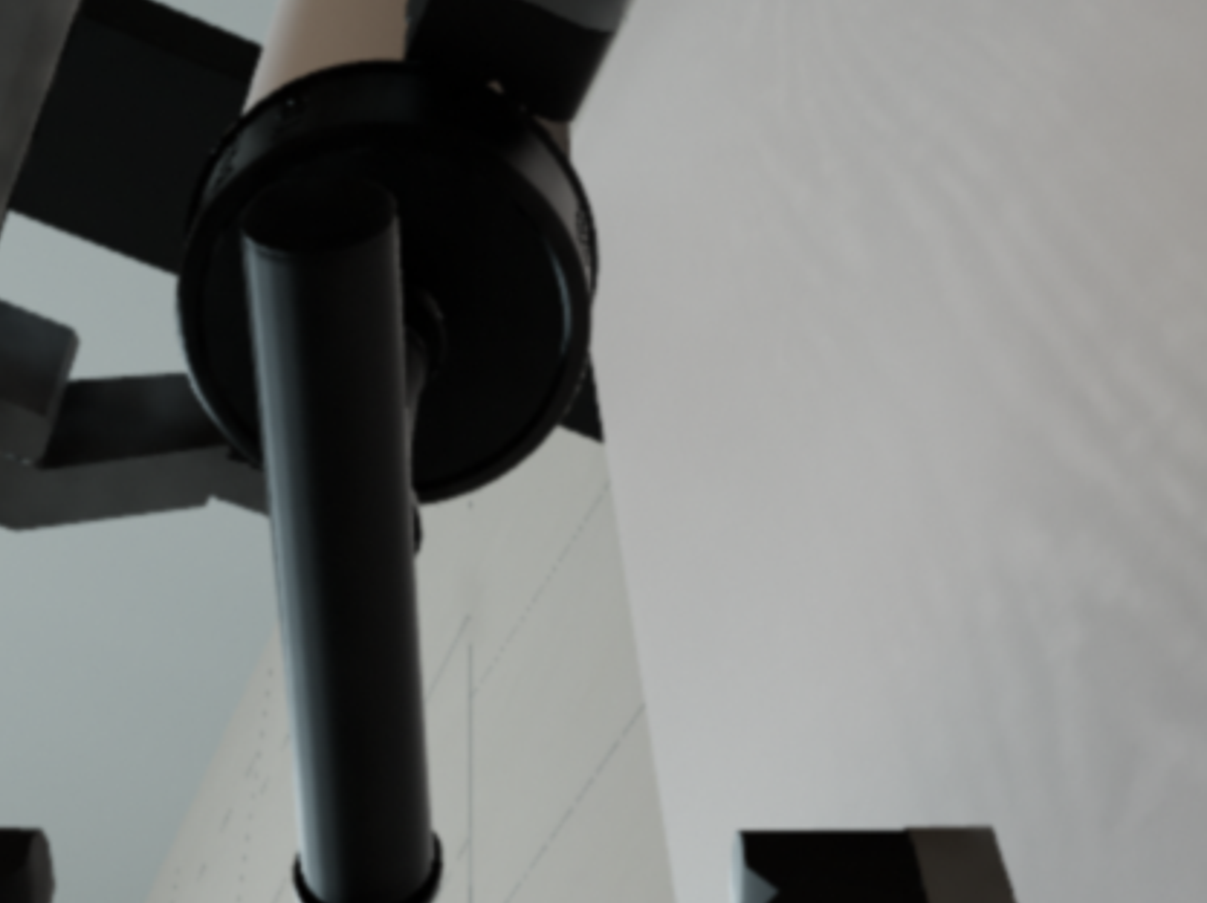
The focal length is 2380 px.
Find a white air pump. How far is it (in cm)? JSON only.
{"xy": [464, 342], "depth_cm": 21.4}
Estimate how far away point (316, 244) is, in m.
0.159
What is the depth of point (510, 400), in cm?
21.7
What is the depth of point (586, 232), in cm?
21.9
